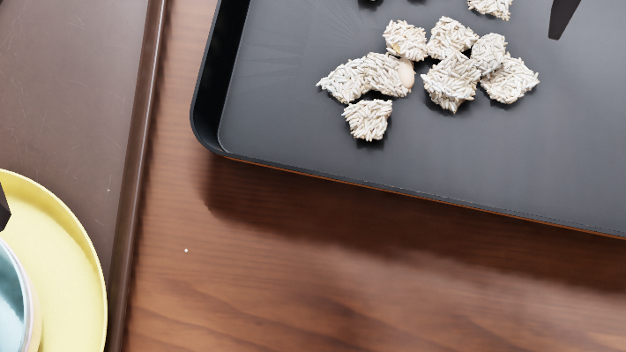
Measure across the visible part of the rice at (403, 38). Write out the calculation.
Actual size: about 2.6 cm
Edges: (383, 32), (425, 46)
Size in the image = sqrt((425 - 383)^2 + (46 - 32)^2) = 44 px
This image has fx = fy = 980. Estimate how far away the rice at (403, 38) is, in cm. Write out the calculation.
Depth = focal length * actual size / size in the image = 980 * 2.6 / 44 = 57.9 cm
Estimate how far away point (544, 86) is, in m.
0.570
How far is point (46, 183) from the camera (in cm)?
60.9
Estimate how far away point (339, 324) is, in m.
0.556
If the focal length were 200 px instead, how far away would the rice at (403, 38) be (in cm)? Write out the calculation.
Depth = focal length * actual size / size in the image = 200 * 2.6 / 44 = 11.8 cm
